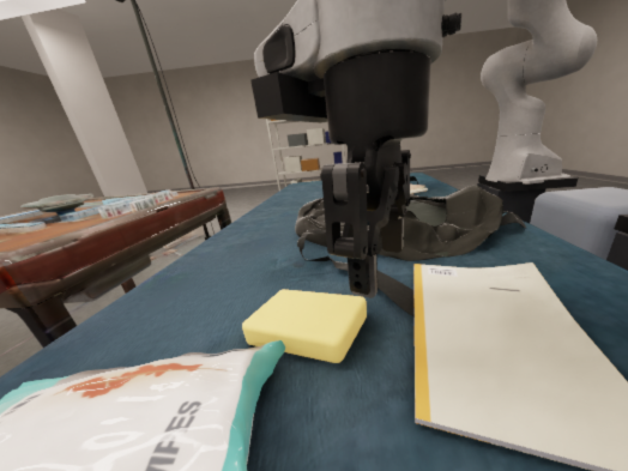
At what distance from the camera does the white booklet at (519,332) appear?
0.193 metres
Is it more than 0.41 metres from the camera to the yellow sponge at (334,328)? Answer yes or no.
no
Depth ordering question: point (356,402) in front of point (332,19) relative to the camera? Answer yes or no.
no
